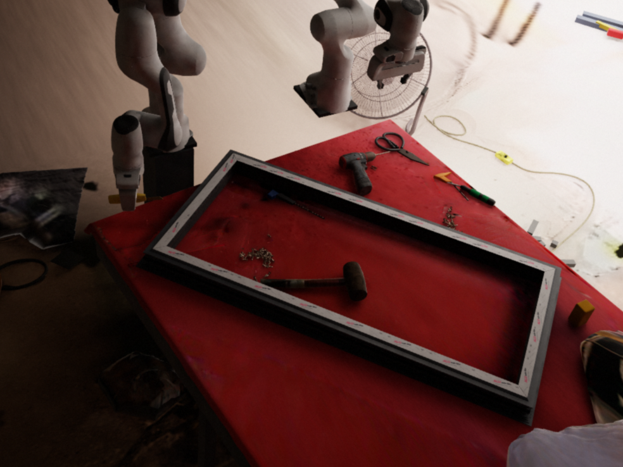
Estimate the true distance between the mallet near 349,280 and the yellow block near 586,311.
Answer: roughly 0.70 m
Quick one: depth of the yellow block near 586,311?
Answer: roughly 2.11 m
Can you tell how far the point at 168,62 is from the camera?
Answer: roughly 2.19 m
